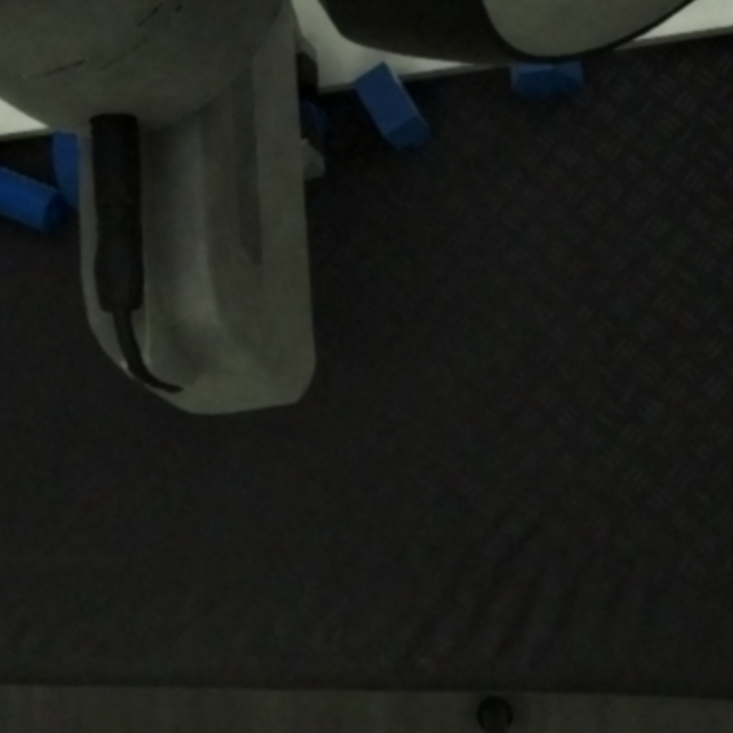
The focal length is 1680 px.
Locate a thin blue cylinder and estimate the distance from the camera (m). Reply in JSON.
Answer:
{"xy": [35, 195], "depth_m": 0.543}

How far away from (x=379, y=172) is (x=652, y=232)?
0.088m

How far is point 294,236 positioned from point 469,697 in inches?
33.30

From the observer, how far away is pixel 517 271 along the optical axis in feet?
1.654

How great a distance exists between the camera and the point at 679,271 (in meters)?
0.489

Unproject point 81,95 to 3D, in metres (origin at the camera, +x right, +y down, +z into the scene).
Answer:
(-0.064, -0.060, 0.370)

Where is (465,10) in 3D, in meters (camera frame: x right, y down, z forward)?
(0.015, -0.055, 0.259)

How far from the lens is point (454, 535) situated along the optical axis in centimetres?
49.7

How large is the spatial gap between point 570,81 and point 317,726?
2.822 feet

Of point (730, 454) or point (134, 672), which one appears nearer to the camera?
point (730, 454)

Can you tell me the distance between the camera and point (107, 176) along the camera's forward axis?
0.381 m

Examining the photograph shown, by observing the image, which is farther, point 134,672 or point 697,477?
point 134,672

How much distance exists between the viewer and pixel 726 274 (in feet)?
1.591

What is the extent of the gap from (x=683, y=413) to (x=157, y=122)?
0.179 metres

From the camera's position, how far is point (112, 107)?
1.244 feet

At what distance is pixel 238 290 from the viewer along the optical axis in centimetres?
40.2

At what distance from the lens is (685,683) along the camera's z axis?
472 millimetres

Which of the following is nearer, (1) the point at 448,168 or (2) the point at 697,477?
(2) the point at 697,477
